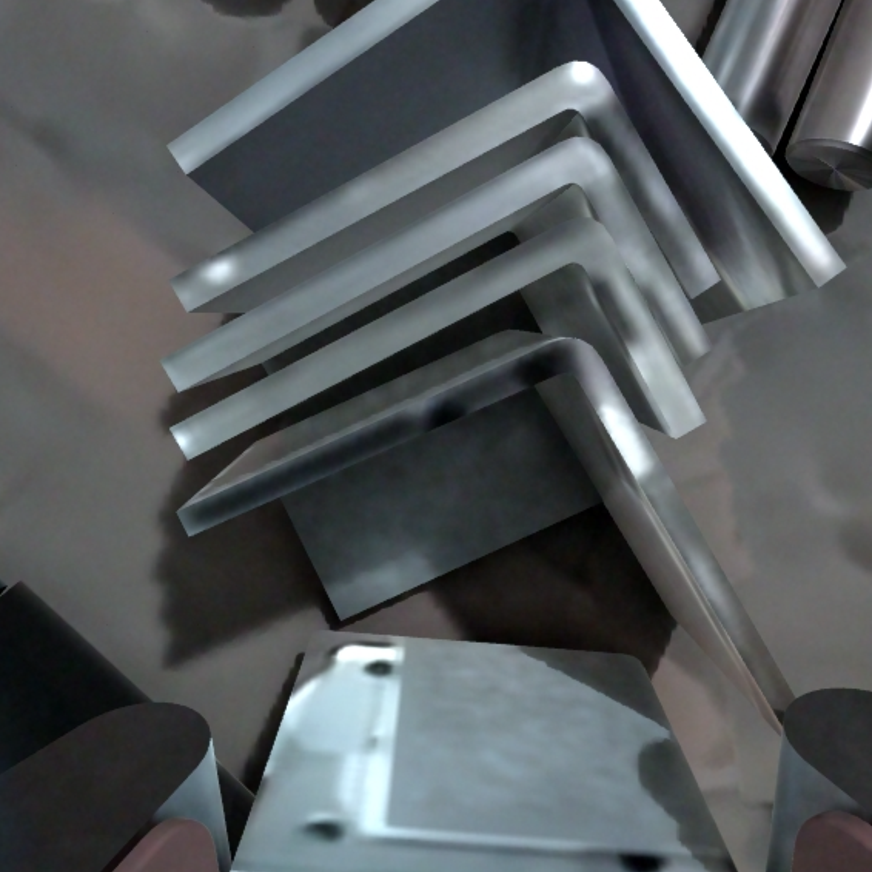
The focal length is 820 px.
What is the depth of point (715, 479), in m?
0.192
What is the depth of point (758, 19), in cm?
16.6
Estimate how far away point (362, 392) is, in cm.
18.0
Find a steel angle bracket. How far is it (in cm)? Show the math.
Position in the image: (421, 780)
Opposite edges: (279, 729), (734, 864)
Size in the image = √((734 − 279)² + (864 − 729)²) = 475 px
Physical size ≈ 7.4 cm
Depth = focal length × physical size / size in the image = 820 × 7.4 / 475 = 12.8 cm
